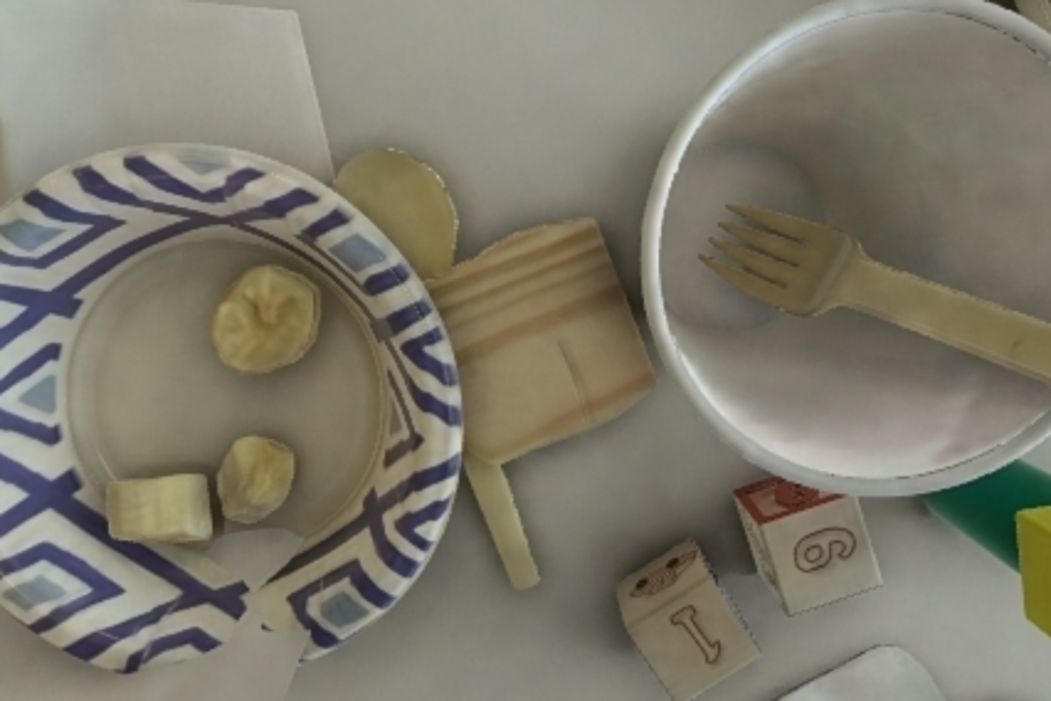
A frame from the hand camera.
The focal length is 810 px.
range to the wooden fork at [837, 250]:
208 mm
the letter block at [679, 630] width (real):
31 mm
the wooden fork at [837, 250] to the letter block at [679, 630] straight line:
119 mm
